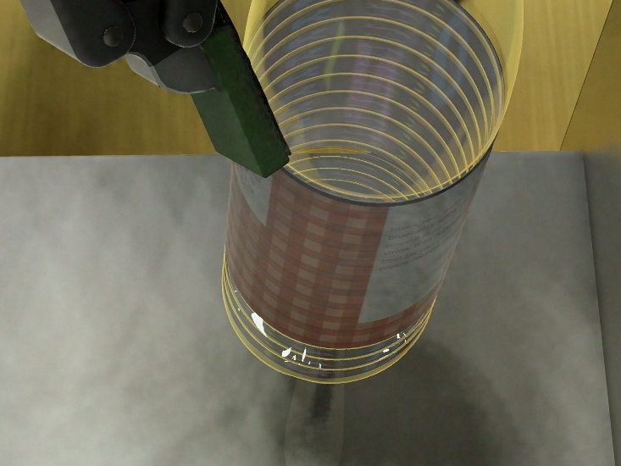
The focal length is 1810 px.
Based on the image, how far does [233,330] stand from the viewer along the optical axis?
537mm

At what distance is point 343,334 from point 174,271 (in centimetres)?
7.5

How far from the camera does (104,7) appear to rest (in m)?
0.372

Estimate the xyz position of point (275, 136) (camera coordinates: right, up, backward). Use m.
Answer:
(-0.008, 0.022, -0.407)

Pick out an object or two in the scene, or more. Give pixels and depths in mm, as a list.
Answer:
- clear bottle (390, 104): 383 mm

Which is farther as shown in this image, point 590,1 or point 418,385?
point 590,1

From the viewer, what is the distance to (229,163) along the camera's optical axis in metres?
0.560

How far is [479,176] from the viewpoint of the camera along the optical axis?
44.2cm

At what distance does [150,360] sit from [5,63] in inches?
17.85

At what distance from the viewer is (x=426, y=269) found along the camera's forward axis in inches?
18.41

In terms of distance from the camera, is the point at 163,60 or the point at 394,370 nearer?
the point at 163,60

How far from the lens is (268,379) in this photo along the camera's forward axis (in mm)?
531

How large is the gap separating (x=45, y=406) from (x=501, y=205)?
0.151 metres

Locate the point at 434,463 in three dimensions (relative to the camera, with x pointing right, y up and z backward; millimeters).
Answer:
(36, -66, -523)

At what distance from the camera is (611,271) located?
52.7 centimetres

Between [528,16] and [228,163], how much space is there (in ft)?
1.480

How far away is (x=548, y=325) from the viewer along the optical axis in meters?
0.542
